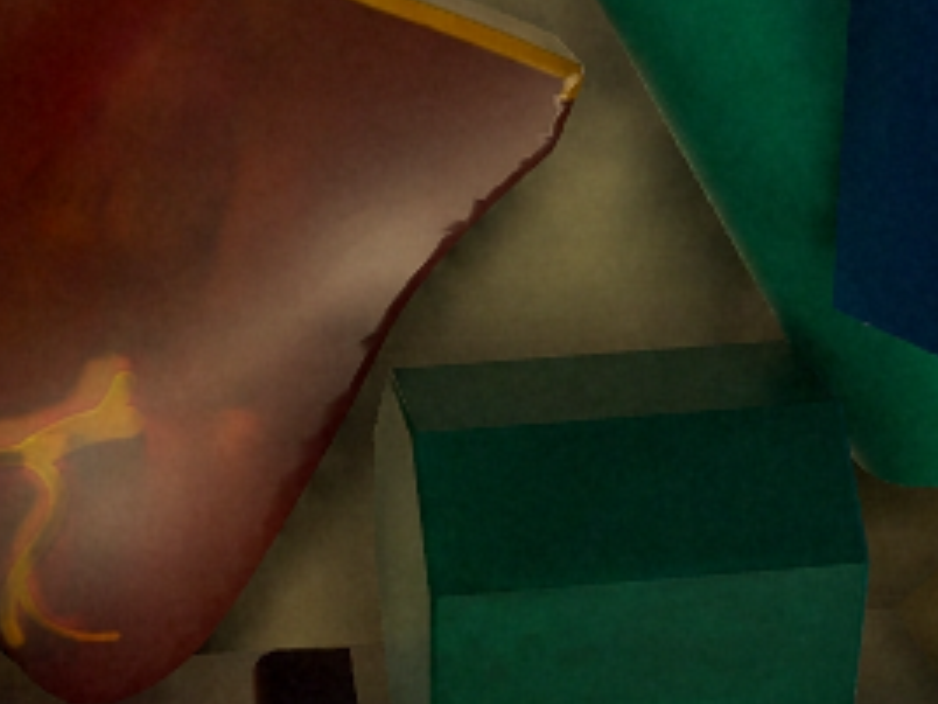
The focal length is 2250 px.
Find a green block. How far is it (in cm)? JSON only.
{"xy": [726, 576], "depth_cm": 19.5}
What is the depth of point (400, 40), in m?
0.195
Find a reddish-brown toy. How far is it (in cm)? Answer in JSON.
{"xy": [92, 96], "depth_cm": 19.3}
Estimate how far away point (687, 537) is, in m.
0.196
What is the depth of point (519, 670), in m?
0.198
